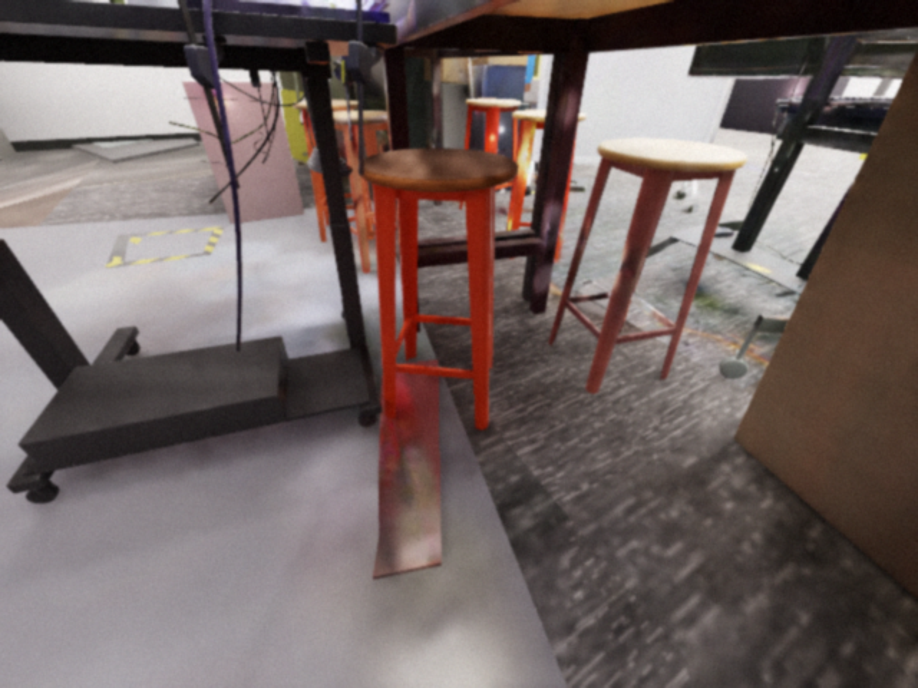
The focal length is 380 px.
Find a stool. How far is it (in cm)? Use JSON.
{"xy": [459, 184], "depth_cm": 66.8}
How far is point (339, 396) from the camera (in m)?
1.003
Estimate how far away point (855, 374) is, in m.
0.700
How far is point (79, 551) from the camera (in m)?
0.778
